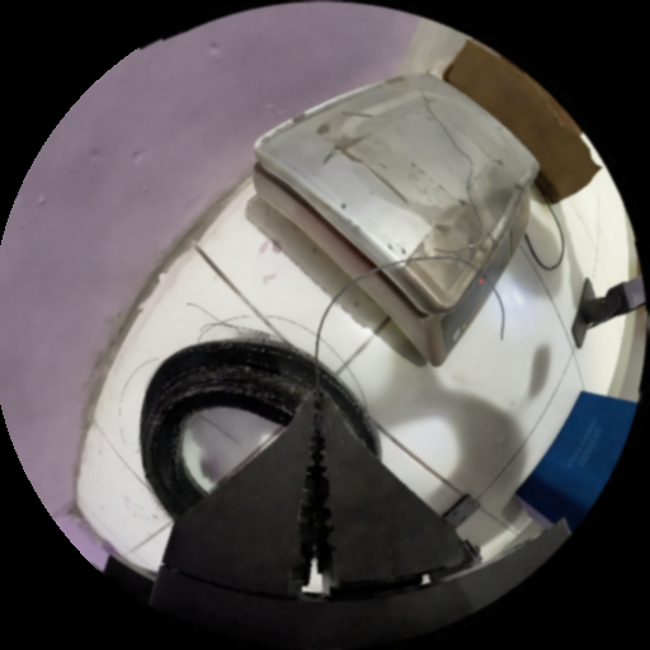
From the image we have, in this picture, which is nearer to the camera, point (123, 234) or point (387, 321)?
point (123, 234)

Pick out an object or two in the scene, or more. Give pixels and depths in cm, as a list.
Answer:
- weighing scale (376,128): 16.2 cm

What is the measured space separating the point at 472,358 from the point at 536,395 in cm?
21.2

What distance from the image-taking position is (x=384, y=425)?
0.287 m

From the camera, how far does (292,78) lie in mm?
157

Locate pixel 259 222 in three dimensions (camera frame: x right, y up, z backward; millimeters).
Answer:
(-89, 139, -285)

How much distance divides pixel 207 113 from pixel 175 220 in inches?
5.34

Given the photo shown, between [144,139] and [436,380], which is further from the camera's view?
[436,380]

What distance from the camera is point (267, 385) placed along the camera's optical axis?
21.1 centimetres

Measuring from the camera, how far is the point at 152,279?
261 mm

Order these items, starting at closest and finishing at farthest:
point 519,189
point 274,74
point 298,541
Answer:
point 298,541 < point 274,74 < point 519,189

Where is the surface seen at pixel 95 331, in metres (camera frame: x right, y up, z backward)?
(-0.310, -0.009, -0.201)

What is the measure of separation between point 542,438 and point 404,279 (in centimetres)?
53.3

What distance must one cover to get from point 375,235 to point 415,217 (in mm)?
41

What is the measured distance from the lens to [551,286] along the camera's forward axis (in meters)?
0.307

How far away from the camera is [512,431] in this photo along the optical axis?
299mm

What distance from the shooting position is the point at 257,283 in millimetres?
283

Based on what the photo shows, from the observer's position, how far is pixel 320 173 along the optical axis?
0.158 metres
